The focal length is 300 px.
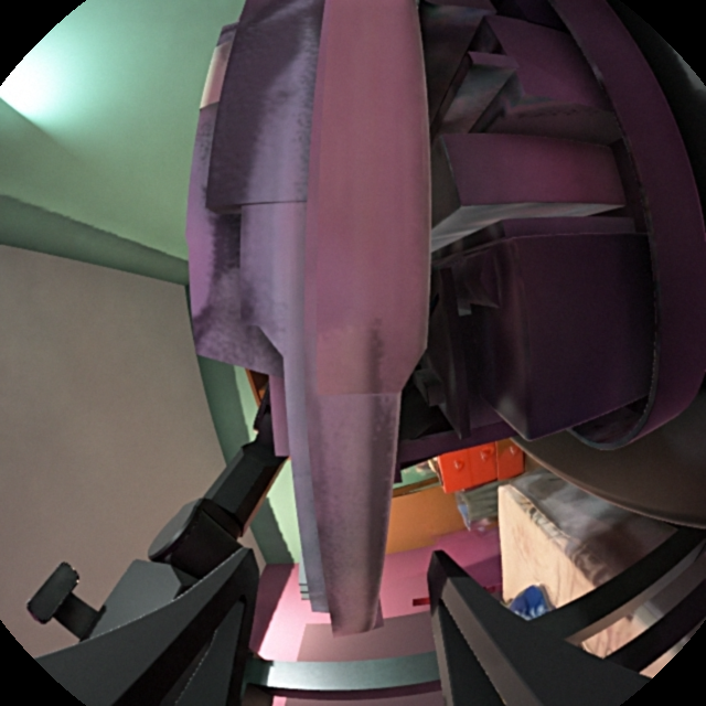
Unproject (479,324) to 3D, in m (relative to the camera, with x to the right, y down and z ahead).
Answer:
(0.043, -0.010, 0.099)

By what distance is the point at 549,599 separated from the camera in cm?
80.8

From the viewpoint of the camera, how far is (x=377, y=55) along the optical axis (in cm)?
4.3

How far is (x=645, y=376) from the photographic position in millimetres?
68

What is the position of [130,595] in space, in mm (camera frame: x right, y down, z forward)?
(-267, 291, 212)

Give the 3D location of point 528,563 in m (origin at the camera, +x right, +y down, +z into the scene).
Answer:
(0.852, 1.017, 1.056)

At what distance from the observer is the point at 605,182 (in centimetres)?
7.0

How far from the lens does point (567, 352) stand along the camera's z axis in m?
0.067

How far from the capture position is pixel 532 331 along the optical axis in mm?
67

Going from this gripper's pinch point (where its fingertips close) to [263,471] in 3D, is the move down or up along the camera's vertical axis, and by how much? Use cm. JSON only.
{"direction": "down", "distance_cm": 14.7}

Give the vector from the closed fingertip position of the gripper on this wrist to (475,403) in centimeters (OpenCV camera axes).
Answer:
(5.3, -4.4, 3.9)

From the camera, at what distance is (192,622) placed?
0.121ft

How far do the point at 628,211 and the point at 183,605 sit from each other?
177 millimetres

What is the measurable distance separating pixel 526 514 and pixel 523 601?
444 mm

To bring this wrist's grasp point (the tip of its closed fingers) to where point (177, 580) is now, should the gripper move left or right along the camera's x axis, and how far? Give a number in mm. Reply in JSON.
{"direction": "left", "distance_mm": 204}

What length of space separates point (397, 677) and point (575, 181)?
429mm

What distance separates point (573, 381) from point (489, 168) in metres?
0.066

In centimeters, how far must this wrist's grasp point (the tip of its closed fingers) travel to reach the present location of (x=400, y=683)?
31.4

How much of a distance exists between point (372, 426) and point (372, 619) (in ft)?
0.266

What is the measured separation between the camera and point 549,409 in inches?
2.79

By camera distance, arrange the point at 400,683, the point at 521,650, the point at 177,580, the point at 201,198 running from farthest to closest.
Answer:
1. the point at 177,580
2. the point at 400,683
3. the point at 201,198
4. the point at 521,650

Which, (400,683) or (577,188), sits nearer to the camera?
(577,188)

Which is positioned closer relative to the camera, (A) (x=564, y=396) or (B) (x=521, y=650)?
(B) (x=521, y=650)

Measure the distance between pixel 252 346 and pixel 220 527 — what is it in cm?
44.5

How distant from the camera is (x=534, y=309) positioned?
2.57 inches

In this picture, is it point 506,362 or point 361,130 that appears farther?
point 506,362

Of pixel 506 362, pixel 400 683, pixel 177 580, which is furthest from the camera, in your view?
pixel 177 580
